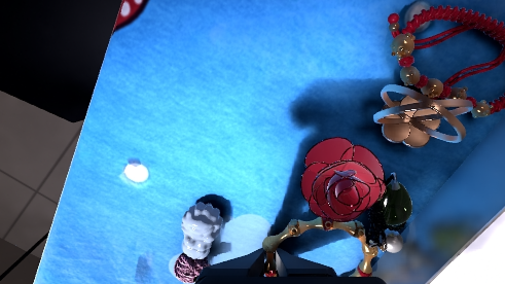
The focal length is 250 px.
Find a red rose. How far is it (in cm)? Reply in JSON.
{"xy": [347, 177], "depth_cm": 12.4}
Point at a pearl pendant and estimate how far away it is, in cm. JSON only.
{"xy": [392, 244], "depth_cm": 14.8}
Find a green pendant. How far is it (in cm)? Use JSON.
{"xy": [401, 206], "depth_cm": 14.0}
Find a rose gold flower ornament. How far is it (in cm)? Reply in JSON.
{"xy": [420, 112], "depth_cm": 12.4}
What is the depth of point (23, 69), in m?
0.50
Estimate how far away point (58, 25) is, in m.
0.47
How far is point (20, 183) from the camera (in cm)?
87.4
